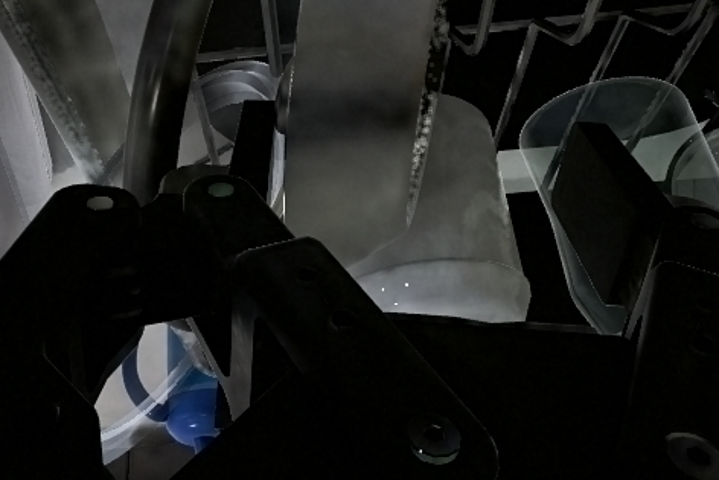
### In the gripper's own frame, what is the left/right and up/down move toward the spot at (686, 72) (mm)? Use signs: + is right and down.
+168, +62

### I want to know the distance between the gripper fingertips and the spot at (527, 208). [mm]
219

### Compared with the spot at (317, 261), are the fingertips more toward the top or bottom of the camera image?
top

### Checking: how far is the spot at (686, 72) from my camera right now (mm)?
374

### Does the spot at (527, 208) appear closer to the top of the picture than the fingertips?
no

